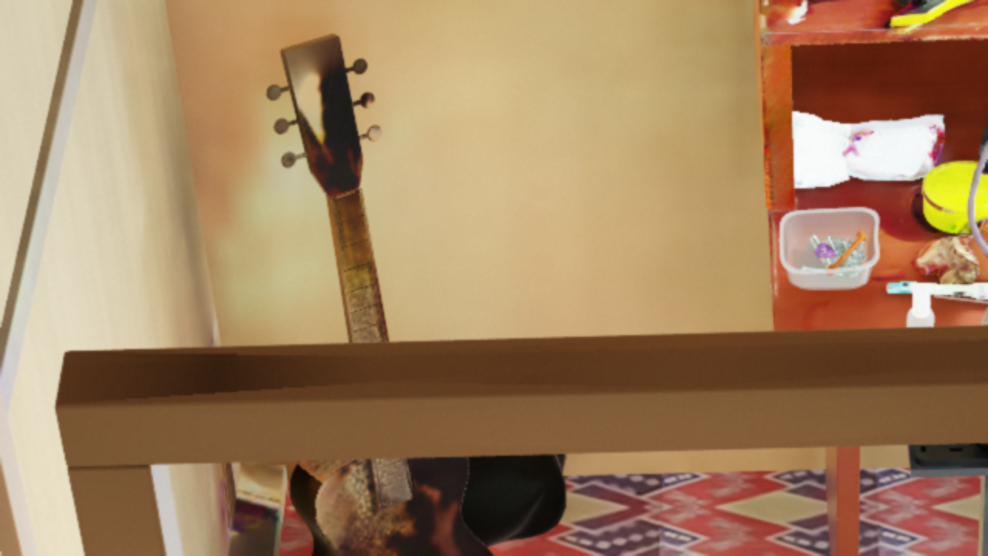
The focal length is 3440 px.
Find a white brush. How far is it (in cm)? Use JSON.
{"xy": [974, 289], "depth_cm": 400.4}
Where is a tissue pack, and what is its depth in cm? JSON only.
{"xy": [911, 147], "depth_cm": 416.2}
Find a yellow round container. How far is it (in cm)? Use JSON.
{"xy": [939, 218], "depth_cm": 408.4}
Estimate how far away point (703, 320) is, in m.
4.78
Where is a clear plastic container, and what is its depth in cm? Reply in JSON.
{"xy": [794, 232], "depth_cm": 408.9}
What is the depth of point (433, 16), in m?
4.44
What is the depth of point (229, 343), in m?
4.84
